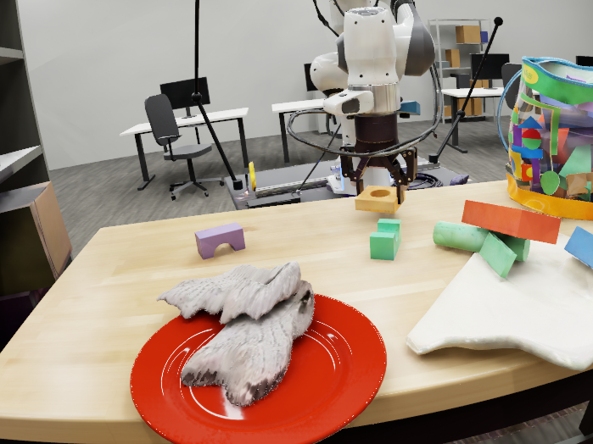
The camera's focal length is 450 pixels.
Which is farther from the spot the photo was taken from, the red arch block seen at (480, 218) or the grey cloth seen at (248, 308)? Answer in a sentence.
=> Between the red arch block seen at (480, 218) and the grey cloth seen at (248, 308), the greater distance from the camera belongs to the red arch block.
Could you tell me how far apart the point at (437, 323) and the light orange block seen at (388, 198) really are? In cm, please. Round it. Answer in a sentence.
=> The point at (437, 323) and the light orange block seen at (388, 198) sit about 35cm from each other.
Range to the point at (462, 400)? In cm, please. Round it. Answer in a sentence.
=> The estimated depth of the point at (462, 400) from the camera is 41cm.
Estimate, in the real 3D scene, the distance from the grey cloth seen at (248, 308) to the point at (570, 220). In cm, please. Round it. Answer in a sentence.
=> A straight line from the grey cloth seen at (248, 308) to the point at (570, 220) would be 61cm long.
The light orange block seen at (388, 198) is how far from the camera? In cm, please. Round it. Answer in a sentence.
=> The light orange block seen at (388, 198) has a depth from the camera of 78cm.
